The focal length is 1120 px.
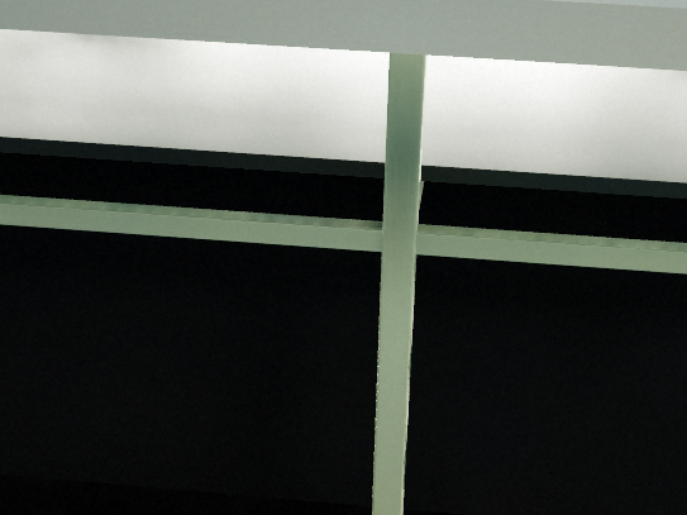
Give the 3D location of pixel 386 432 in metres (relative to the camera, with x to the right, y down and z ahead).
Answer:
(0.055, 0.225, 1.440)

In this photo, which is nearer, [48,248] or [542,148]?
[542,148]

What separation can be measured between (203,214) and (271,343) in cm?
31.8

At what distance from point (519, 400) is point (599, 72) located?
515 millimetres

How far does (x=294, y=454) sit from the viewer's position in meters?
1.695

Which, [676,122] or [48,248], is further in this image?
[48,248]

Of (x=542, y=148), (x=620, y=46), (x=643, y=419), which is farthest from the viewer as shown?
(x=643, y=419)

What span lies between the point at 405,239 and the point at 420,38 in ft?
1.365

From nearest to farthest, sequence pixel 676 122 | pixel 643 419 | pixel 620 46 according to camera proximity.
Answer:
pixel 620 46 < pixel 676 122 < pixel 643 419

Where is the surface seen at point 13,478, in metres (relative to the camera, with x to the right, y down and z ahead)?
(-0.516, 0.347, 1.772)

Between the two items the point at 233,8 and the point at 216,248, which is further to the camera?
the point at 216,248

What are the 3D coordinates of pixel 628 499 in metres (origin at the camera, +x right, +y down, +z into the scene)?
(0.425, 0.361, 1.654)

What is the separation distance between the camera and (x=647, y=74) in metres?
1.704

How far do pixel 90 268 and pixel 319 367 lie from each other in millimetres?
353

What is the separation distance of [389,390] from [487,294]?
0.224 meters

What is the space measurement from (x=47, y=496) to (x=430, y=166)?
32.96 inches

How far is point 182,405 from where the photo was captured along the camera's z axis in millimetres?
1682

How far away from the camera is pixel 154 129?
1.416 metres

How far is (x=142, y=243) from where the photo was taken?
1.576m

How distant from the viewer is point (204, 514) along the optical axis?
5.570 feet

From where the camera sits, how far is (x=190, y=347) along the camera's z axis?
1.638 m

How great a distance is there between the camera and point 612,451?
63.84 inches

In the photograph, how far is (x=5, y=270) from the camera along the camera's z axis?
1.622 metres
